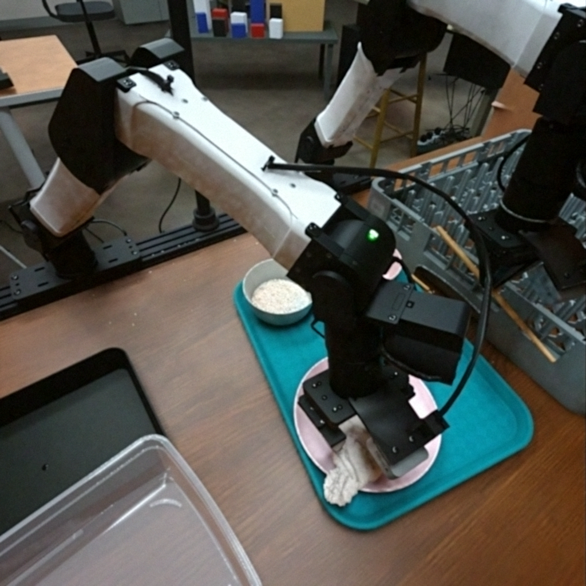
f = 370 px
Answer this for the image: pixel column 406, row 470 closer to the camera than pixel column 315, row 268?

no

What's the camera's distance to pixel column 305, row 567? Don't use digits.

thirty-eight centimetres

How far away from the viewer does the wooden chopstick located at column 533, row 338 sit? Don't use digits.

forty-three centimetres

